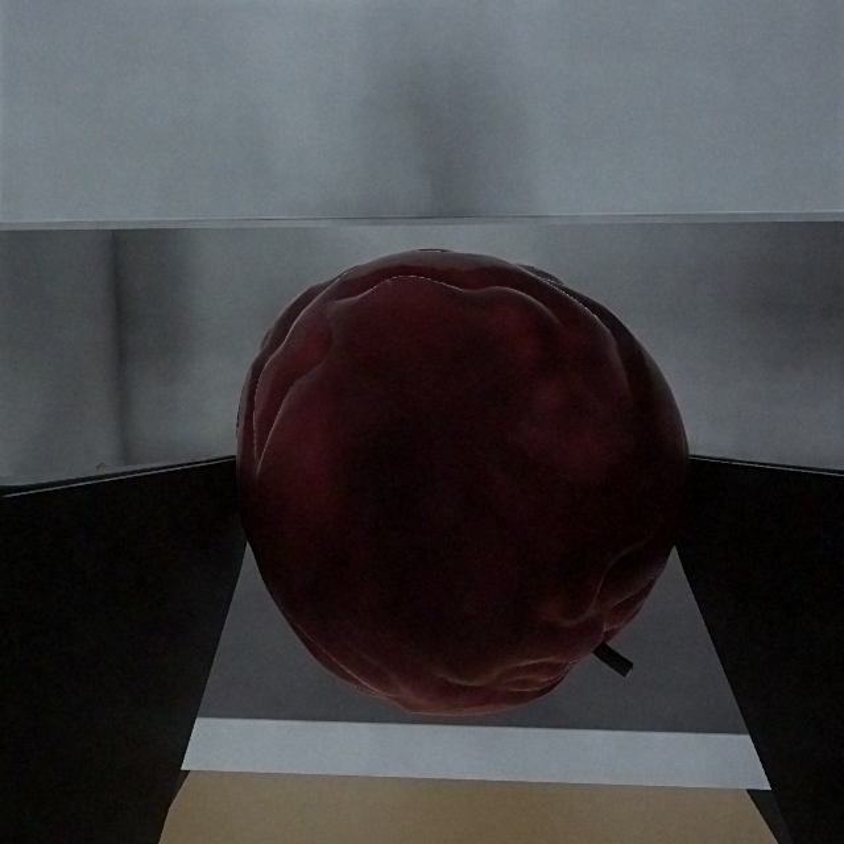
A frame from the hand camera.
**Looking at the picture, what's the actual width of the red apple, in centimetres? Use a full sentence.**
The width of the red apple is 6.3 cm.

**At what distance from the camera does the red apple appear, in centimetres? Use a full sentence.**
The red apple lies at roughly 8.6 cm from the camera.

